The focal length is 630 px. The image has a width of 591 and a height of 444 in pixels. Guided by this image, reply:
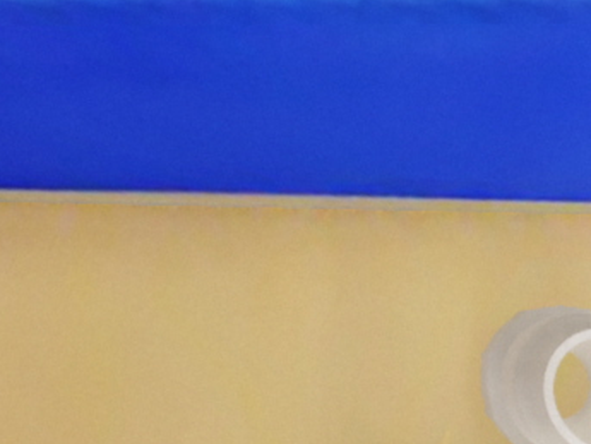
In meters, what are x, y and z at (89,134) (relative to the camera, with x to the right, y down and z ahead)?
(-0.051, -0.023, 0.162)

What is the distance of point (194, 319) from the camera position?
21.6cm

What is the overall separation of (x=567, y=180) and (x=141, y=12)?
12.4 centimetres

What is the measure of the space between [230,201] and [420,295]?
7.2 cm

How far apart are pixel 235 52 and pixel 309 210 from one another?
0.355ft

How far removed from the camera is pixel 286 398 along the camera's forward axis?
206mm

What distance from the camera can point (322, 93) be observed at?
0.416 ft

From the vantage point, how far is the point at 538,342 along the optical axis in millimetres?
158

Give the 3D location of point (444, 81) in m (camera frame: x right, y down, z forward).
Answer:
(0.029, -0.027, 0.117)

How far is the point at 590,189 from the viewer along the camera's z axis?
0.584 ft

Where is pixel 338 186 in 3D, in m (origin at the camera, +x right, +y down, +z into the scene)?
(0.014, -0.012, 0.192)

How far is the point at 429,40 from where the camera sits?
0.337 ft

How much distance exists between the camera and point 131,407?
21.3cm

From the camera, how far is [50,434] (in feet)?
0.709

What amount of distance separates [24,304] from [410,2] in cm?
18.0

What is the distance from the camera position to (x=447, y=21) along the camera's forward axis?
0.319 feet
